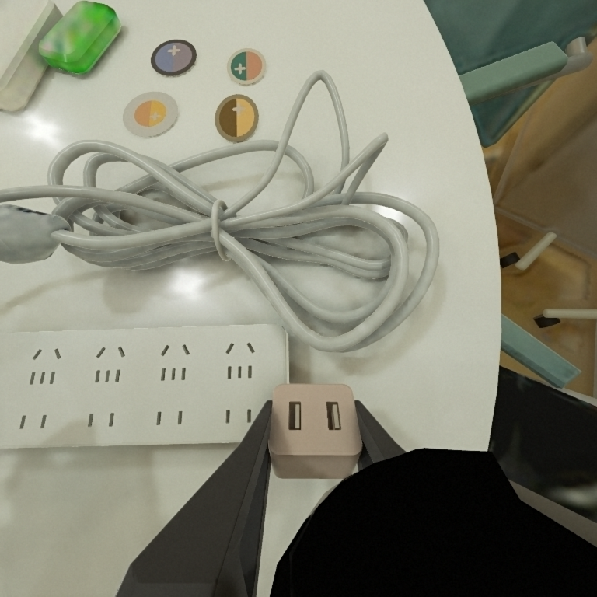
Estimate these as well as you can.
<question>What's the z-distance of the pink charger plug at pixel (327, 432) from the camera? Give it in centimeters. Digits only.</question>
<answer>10.7</answer>
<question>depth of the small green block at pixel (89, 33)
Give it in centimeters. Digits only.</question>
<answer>24.9</answer>
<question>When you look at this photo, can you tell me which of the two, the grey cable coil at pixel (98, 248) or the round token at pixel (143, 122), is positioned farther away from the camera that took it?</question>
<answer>round token</answer>
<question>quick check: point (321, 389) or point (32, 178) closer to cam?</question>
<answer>point (321, 389)</answer>
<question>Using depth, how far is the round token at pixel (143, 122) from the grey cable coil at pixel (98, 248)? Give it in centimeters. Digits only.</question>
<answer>16.9</answer>
